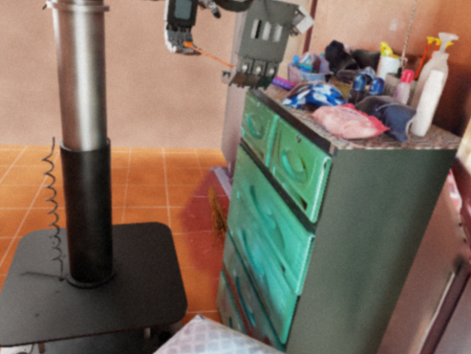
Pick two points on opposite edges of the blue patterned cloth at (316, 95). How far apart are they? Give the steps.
True size ~ 16.0 cm
Opposite edges: (286, 95), (342, 95)
Apparent size = 342 - 286 = 56 px
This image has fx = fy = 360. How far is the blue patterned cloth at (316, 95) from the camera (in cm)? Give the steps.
Depth = focal length * true size / apparent size = 360 * 16.0 / 56 = 102.9 cm
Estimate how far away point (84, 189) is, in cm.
115.5
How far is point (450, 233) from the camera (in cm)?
80.3
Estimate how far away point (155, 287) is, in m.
1.333
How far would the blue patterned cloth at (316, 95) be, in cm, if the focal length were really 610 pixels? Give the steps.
Depth = focal length * true size / apparent size = 610 * 16.0 / 56 = 174.3 cm
